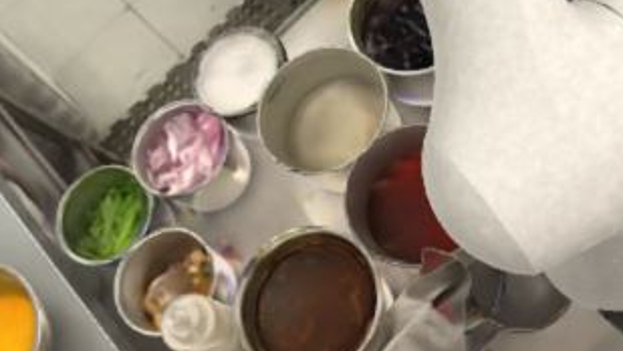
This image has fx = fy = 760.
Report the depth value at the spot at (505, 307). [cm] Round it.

125

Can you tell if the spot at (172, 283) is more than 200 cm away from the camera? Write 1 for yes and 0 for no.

0

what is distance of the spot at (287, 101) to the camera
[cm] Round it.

93

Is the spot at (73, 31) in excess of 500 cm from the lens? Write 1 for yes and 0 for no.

0

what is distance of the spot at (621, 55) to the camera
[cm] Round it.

35

